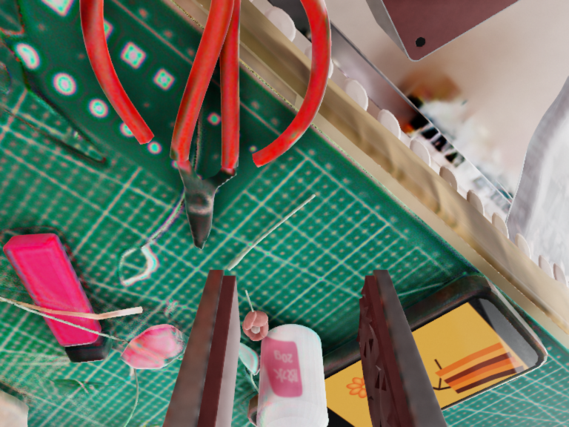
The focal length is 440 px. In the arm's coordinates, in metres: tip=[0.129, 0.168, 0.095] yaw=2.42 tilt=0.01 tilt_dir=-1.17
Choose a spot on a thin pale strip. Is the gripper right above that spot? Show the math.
Thin pale strip: at (120, 312)
Where the gripper would land: (295, 156)
Error right in the image: about -0.087 m
Error up in the image: about -0.083 m
Image right, in the arm's axes = (cos(yaw), sin(yaw)) = (cos(2.42), sin(2.42)) = (-0.751, 0.661)
Image up, in the arm's axes = (-sin(yaw), cos(yaw)) = (-0.661, -0.751)
Move = error right * image right + error up * image up = -0.087 * (-0.751, 0.661) + (-0.083) * (-0.661, -0.751) = (0.120, 0.005) m
New position = tip + move = (0.129, 0.168) + (0.120, 0.005) = (0.249, 0.173) m
Length of the move = sqrt(0.120^2 + 0.005^2) = 0.120 m
Lined up (within 0.02 m)? 0.120 >= 0.02, so no
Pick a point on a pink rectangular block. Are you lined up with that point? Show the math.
Pink rectangular block: at (37, 272)
Where the gripper would land: (295, 156)
Error right in the image: about -0.120 m
Error up in the image: about -0.055 m
Image right, in the arm's axes = (cos(yaw), sin(yaw)) = (cos(2.42), sin(2.42)) = (-0.751, 0.661)
Image up, in the arm's axes = (-sin(yaw), cos(yaw)) = (-0.661, -0.751)
Move = error right * image right + error up * image up = -0.120 * (-0.751, 0.661) + (-0.055) * (-0.661, -0.751) = (0.126, -0.038) m
New position = tip + move = (0.129, 0.168) + (0.126, -0.038) = (0.255, 0.130) m
Length of the move = sqrt(0.126^2 + (-0.038)^2) = 0.132 m
Lined up (within 0.02 m)? 0.132 >= 0.02, so no
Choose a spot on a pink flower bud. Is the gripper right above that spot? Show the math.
Pink flower bud: at (256, 326)
Where the gripper would land: (295, 156)
Error right in the image: about -0.018 m
Error up in the image: about -0.090 m
Image right, in the arm's axes = (cos(yaw), sin(yaw)) = (cos(2.42), sin(2.42)) = (-0.751, 0.661)
Image up, in the arm's axes = (-sin(yaw), cos(yaw)) = (-0.661, -0.751)
Move = error right * image right + error up * image up = -0.018 * (-0.751, 0.661) + (-0.090) * (-0.661, -0.751) = (0.073, 0.056) m
New position = tip + move = (0.129, 0.168) + (0.073, 0.056) = (0.202, 0.224) m
Length of the move = sqrt(0.073^2 + 0.056^2) = 0.092 m
Lined up (within 0.02 m)? 0.092 >= 0.02, so no
